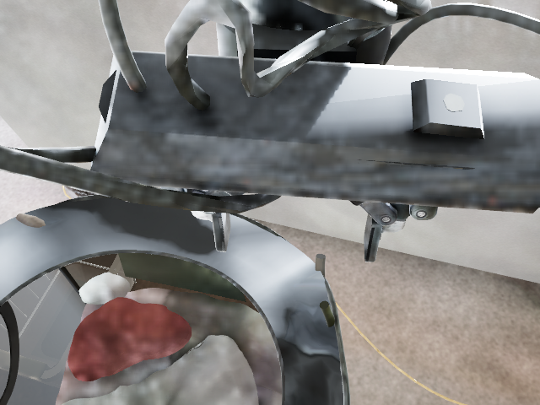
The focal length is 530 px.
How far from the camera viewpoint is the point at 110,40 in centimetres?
14.6

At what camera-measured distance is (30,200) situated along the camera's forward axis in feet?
4.18

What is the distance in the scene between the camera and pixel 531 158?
0.14m

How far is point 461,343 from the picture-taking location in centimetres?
100.2

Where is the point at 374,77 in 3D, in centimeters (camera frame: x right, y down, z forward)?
(3.1, -3.7, 15.6)

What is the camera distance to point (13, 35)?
73.6 centimetres

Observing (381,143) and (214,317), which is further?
(214,317)

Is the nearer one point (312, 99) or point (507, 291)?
point (312, 99)

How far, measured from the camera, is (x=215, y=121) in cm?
15.0

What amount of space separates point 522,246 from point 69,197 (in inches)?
38.83

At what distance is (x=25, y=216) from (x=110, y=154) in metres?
0.43

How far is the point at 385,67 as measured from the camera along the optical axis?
6.43 inches

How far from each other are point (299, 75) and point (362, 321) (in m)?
0.94

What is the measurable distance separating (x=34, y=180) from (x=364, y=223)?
2.796 ft

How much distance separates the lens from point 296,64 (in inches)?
4.53

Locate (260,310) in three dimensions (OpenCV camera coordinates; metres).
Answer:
(-0.009, 0.099, 0.479)

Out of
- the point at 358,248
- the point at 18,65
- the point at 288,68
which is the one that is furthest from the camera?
the point at 358,248

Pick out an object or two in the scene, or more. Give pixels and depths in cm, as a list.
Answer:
- red garment (131,323): 59.2 cm
